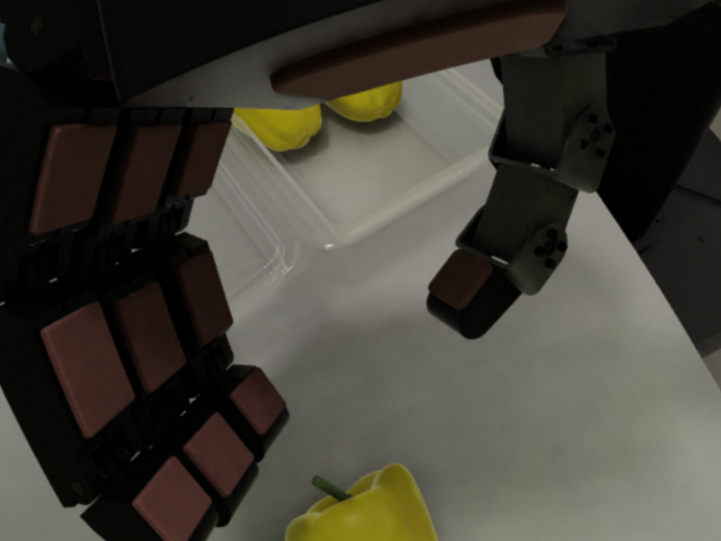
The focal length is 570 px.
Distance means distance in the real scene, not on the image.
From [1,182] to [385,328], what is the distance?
275 mm

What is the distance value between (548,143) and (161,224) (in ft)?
0.462

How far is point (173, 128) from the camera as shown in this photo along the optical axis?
0.520 feet

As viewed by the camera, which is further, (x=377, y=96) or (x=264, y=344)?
(x=377, y=96)

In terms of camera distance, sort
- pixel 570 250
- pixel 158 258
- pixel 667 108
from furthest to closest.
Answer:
pixel 667 108, pixel 570 250, pixel 158 258

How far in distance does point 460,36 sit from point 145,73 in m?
0.062

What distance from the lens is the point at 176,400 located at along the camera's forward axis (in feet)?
0.605

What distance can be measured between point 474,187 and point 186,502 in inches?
13.07

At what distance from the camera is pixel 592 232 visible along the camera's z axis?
0.396m

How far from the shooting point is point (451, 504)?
0.302m

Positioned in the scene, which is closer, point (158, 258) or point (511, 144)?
point (158, 258)

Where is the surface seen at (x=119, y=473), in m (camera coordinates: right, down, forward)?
(-0.068, 0.054, 0.142)

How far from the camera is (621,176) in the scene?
663mm

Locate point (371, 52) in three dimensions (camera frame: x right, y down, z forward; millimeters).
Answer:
(1, -43, 108)

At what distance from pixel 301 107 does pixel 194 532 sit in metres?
0.137

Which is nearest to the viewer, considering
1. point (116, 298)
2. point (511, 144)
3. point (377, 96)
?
point (116, 298)

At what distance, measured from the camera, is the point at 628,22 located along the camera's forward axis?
5.76 inches

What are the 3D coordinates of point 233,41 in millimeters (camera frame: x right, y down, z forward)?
(-22, -38, 89)

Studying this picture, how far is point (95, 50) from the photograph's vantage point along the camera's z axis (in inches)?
4.01

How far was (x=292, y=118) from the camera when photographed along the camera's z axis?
0.403 meters

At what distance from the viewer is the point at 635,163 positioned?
0.636 metres

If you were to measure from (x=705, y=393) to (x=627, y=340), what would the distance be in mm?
66

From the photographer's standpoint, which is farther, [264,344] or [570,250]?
[570,250]
